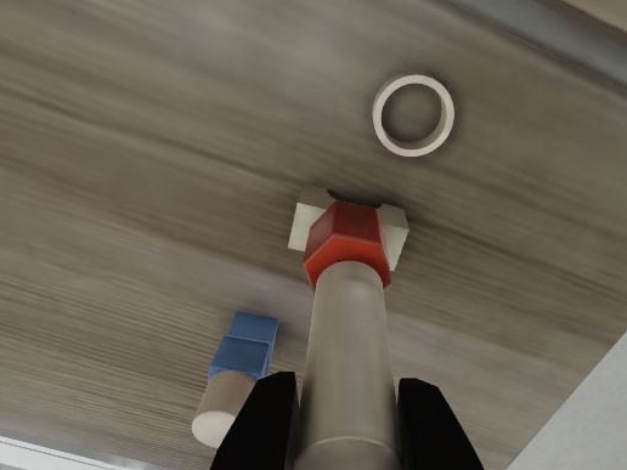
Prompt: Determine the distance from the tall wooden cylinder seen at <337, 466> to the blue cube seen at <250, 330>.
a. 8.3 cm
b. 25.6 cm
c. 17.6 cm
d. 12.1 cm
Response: c.

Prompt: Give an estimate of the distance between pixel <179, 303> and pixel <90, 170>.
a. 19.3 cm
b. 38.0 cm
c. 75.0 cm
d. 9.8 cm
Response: d.

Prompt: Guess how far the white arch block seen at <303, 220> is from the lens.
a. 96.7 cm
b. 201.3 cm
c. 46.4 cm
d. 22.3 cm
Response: d.

